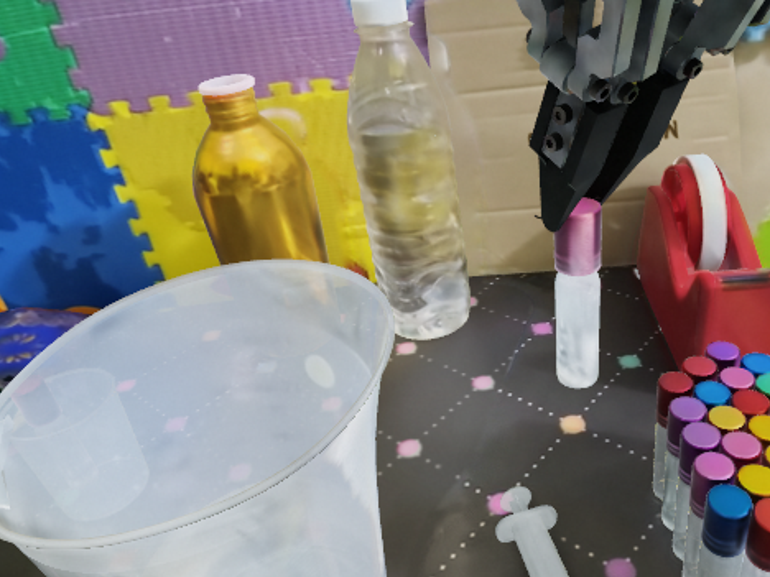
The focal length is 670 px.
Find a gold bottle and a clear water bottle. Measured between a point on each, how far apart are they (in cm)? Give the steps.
Gold bottle: pixel (265, 204), depth ≈ 41.9 cm
Clear water bottle: pixel (433, 298), depth ≈ 46.3 cm
Offset in the image plane ≈ 11.8 cm
Depth offset = 46.3 - 41.9 = 4.4 cm
Straight-line distance = √(offset in the image plane² + depth offset²) = √(11.8² + 4.4²) = 12.6 cm
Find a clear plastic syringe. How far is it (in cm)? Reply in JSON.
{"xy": [517, 526], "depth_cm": 32.7}
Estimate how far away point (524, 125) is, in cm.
51.4
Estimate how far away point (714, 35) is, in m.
0.18
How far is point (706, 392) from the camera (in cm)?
30.5
